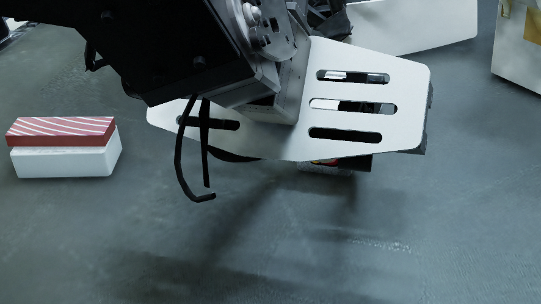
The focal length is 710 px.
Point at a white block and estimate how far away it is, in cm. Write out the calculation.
Location: (80, 157)
Edges: (15, 171), (122, 148)
Size in pixels = sqrt((122 - 15)^2 + (171 - 148)^2) = 109 px
Real size: about 7.8 cm
Depth = focal length * real size / size in pixels = 710 * 7.8 / 109 = 50.8 cm
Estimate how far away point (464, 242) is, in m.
0.407
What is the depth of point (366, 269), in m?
0.399
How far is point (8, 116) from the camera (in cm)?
59.4
